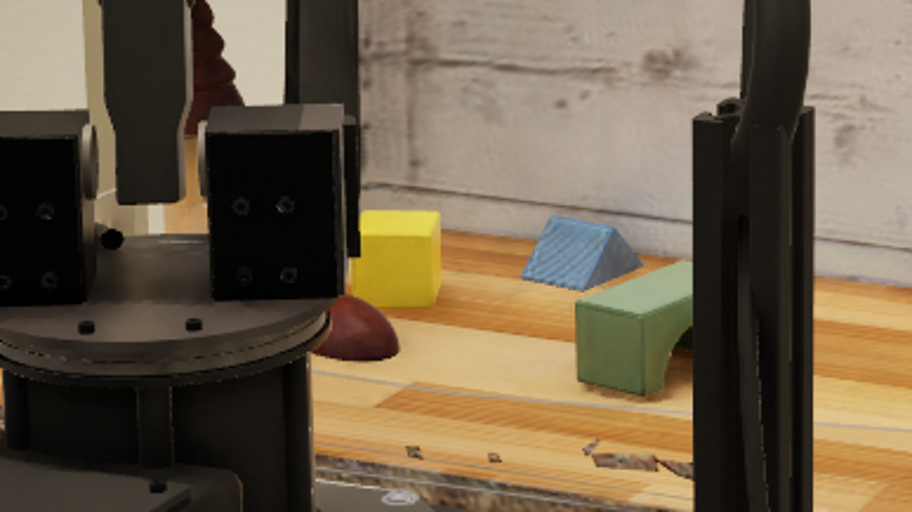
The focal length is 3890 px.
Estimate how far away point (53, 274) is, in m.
1.043
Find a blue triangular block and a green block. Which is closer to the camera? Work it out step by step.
Blue triangular block: pixel (576, 248), depth ~ 144.0 cm
Green block: pixel (637, 319), depth ~ 129.9 cm
Compare the depths: 129.9 < 144.0
Closer: green block
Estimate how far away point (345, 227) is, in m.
1.063
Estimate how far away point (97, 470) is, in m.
1.029
